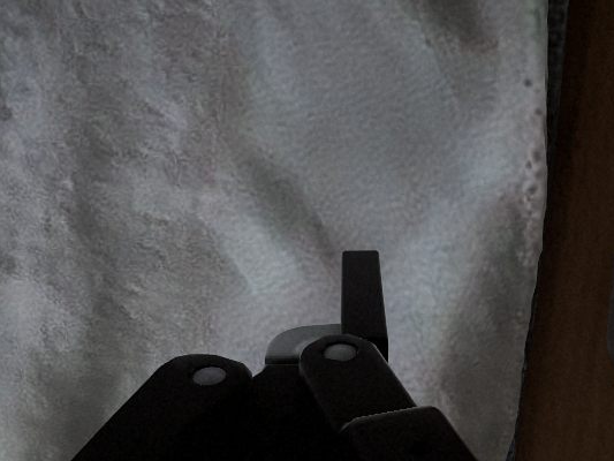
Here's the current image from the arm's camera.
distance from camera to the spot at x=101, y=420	21.8 cm.
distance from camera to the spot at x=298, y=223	19.5 cm.
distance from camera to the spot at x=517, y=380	19.9 cm.
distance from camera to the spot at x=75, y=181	19.4 cm.
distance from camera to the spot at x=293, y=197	19.4 cm.
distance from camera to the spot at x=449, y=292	18.8 cm.
